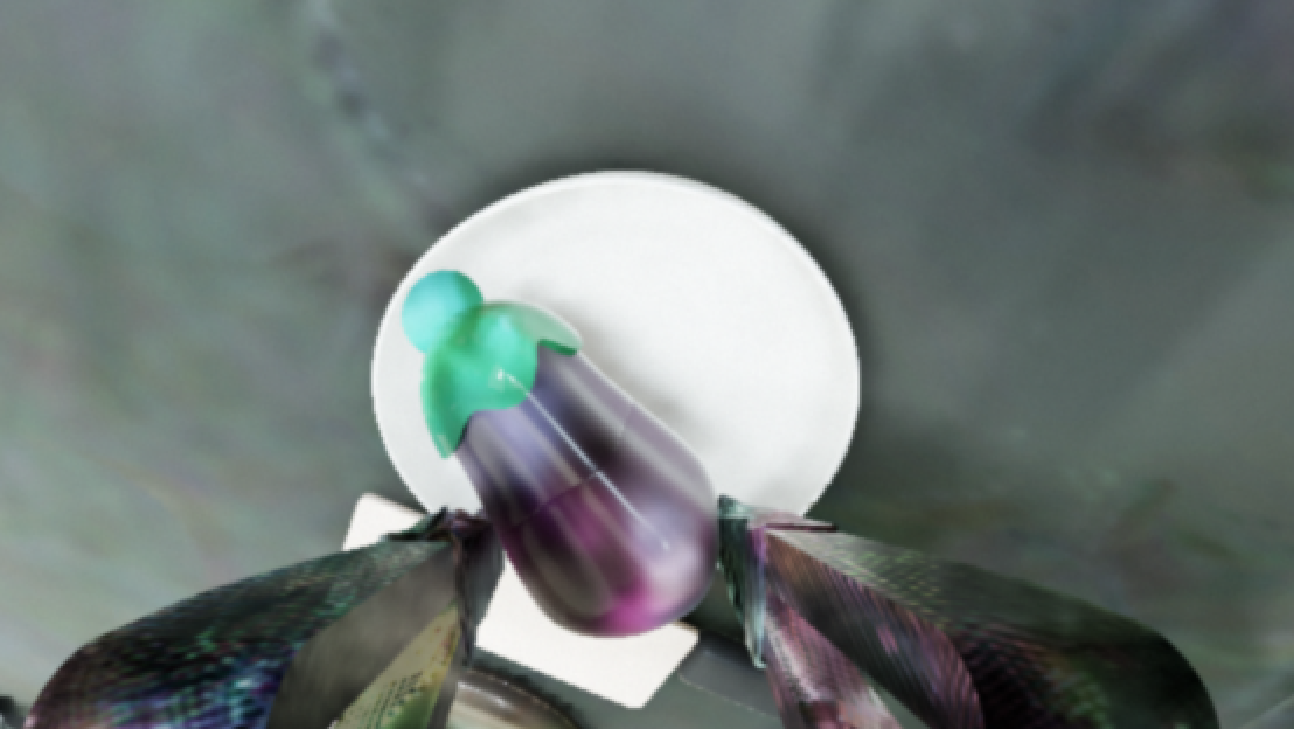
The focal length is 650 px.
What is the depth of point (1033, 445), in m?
0.145
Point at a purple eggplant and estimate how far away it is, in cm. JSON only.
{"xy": [522, 442], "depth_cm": 10.7}
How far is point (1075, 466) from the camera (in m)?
0.147
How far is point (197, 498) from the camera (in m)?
0.180
